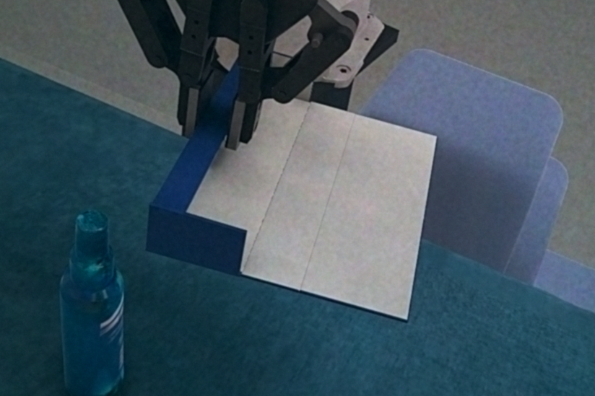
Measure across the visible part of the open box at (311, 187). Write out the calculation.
Real size: about 14.5 cm
Edge pixels: (182, 151), (424, 219)
Size in pixels = sqrt((424 - 182)^2 + (219 - 151)^2) = 251 px
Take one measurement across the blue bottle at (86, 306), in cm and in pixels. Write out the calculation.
Real size: about 3.6 cm
Edge pixels: (60, 306), (122, 306)
Size in pixels = 122 - 60 = 62 px
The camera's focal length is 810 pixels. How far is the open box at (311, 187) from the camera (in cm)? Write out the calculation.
Distance from the camera = focal length * real size / size in pixels = 810 * 14.5 / 251 = 46.8 cm
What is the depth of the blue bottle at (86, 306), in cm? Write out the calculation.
Distance from the camera = focal length * real size / size in pixels = 810 * 3.6 / 62 = 47.0 cm
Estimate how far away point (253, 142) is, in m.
0.499
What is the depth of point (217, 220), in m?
0.441
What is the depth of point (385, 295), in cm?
42.3
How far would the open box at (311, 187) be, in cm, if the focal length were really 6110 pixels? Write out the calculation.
Distance from the camera = focal length * real size / size in pixels = 6110 * 14.5 / 251 = 353.0 cm
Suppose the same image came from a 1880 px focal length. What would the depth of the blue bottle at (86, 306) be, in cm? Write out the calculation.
Distance from the camera = focal length * real size / size in pixels = 1880 * 3.6 / 62 = 109.2 cm
